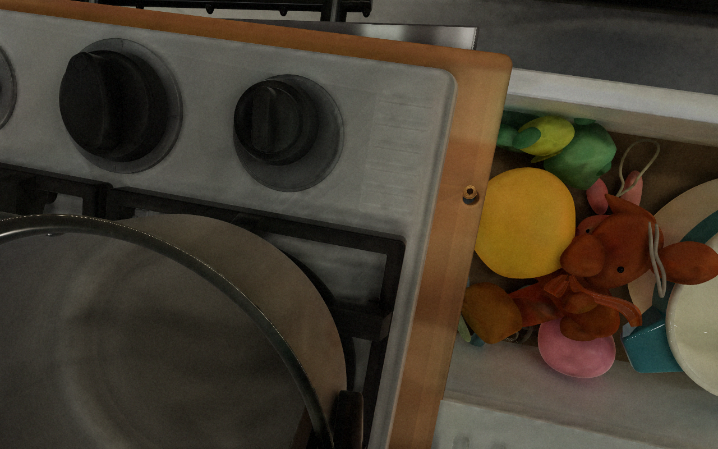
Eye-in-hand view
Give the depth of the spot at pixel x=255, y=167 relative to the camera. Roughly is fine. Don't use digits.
Eighteen centimetres.
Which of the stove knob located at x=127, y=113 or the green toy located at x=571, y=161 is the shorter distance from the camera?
The stove knob.
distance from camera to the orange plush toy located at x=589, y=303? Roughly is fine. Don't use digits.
Twenty-one centimetres.
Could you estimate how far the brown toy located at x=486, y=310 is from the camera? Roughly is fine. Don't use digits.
Twenty-four centimetres.
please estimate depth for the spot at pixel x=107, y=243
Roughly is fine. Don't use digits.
Fifteen centimetres.
